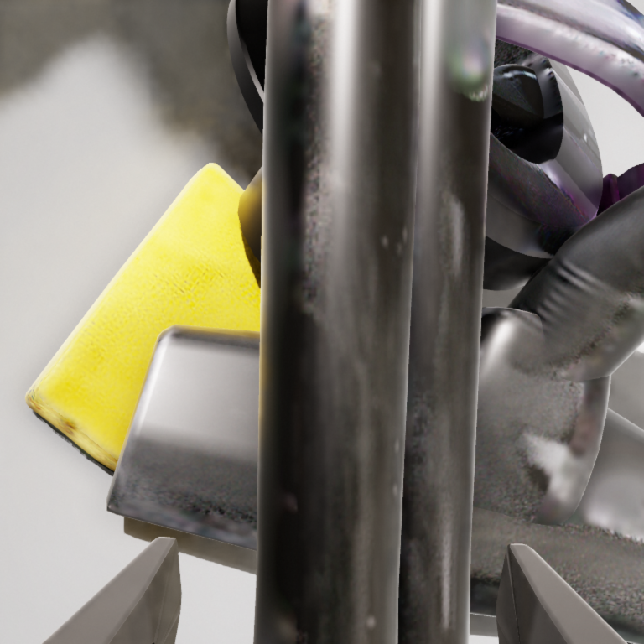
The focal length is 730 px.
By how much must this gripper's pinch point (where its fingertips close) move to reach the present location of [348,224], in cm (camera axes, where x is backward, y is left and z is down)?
(-3.4, -0.3, -5.8)

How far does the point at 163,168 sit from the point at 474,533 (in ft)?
0.583

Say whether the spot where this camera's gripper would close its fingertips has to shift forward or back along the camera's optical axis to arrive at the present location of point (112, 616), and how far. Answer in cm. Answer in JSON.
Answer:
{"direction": "back", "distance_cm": 2.6}

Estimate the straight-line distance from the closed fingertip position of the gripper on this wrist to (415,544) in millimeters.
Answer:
63

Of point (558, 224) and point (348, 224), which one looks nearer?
point (348, 224)

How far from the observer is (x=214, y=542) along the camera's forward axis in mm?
266

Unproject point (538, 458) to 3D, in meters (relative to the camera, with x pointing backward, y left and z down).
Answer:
(-0.229, -0.068, 0.043)

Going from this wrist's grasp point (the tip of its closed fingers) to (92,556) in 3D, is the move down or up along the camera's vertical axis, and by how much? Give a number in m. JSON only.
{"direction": "down", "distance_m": 0.037}

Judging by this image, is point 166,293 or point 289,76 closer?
point 289,76

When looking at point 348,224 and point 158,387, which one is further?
point 158,387

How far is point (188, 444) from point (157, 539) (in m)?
0.111

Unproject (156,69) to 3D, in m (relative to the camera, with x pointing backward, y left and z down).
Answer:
(-0.280, 0.063, -0.097)

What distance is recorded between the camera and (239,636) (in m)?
0.250

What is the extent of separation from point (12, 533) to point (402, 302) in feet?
0.470

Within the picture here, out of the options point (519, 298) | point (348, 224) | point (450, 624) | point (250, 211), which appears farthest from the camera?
point (250, 211)

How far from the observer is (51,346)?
0.813 feet

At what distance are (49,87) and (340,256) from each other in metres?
0.158

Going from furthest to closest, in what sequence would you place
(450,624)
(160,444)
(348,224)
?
(160,444), (450,624), (348,224)

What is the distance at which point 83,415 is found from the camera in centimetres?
22.7

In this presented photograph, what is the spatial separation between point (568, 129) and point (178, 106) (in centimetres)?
14.8

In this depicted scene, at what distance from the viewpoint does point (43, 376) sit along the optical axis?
0.740ft

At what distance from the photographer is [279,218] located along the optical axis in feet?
0.494

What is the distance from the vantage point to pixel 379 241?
14.7cm

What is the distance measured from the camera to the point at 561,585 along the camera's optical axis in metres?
0.093

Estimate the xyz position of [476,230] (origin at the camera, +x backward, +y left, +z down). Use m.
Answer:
(-0.175, -0.037, -0.022)

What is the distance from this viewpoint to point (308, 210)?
14.7 centimetres

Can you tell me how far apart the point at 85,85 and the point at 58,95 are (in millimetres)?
12
